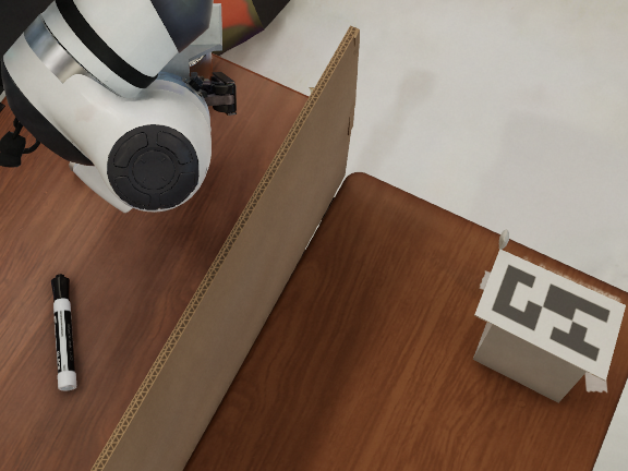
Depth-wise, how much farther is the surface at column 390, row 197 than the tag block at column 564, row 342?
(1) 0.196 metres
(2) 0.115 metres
1
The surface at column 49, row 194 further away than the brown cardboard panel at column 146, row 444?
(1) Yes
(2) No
1
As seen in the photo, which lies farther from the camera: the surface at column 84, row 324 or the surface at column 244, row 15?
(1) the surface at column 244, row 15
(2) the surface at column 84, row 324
1
